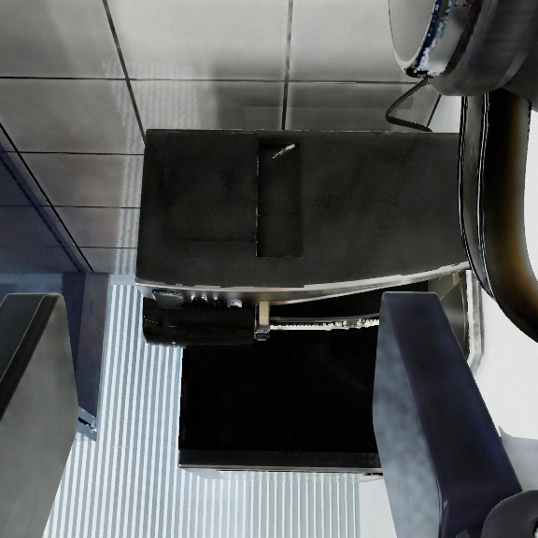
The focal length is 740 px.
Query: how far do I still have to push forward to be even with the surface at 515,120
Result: The axial distance from the jaws to the surface at 515,120 is 7.1 centimeters.
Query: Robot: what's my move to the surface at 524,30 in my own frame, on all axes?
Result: To land the fingertips on the surface at 524,30, translate the gripper 5.3 centimeters to the right, 3.5 centimeters up and 5.2 centimeters forward.
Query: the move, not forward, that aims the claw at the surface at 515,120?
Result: Pointing the fingers straight at the surface at 515,120 calls for a shift of 6.1 centimeters to the right and 1.4 centimeters up.
